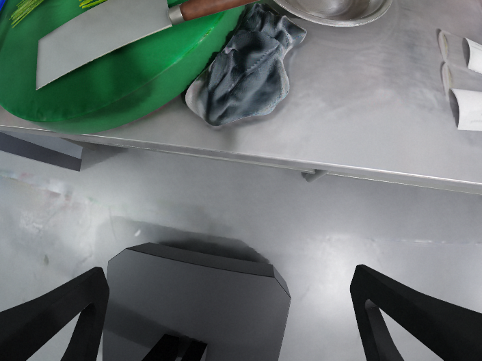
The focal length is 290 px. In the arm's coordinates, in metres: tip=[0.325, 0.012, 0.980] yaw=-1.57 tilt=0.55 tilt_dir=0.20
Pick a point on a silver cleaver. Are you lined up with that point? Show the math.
Silver cleaver: pixel (120, 13)
Where the gripper would land: (259, 217)
Gap right in the picture ≈ -0.149 m
Gap up in the picture ≈ 0.260 m
Picture right, in the arm's axes = (cos(yaw), sin(yaw)) = (cos(-1.57), sin(-1.57)) = (0.001, -1.000)
Picture up, in the arm's axes = (-sin(yaw), cos(yaw)) = (1.000, 0.001)
Move = gap right * picture right + gap up * picture up = -0.149 * (0.001, -1.000) + 0.260 * (1.000, 0.001) = (0.260, 0.149) m
New position = tip + move = (0.325, 0.012) + (0.260, 0.149) = (0.585, 0.161) m
Length of the move = sqrt(0.260^2 + 0.149^2) = 0.300 m
Lined up (within 0.02 m)? 0.300 >= 0.02, so no
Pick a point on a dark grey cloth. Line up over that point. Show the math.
Dark grey cloth: pixel (228, 85)
Where the gripper would land: (259, 217)
Gap right in the picture ≈ -0.022 m
Gap up in the picture ≈ 0.171 m
Picture right, in the arm's axes = (cos(yaw), sin(yaw)) = (cos(-1.57), sin(-1.57)) = (0.001, -1.000)
Picture up, in the arm's axes = (-sin(yaw), cos(yaw)) = (1.000, 0.001)
Move = gap right * picture right + gap up * picture up = -0.022 * (0.001, -1.000) + 0.171 * (1.000, 0.001) = (0.171, 0.022) m
New position = tip + move = (0.325, 0.012) + (0.171, 0.022) = (0.496, 0.034) m
Length of the move = sqrt(0.171^2 + 0.022^2) = 0.172 m
Lined up before the move (within 0.02 m)? 0.172 >= 0.02, so no
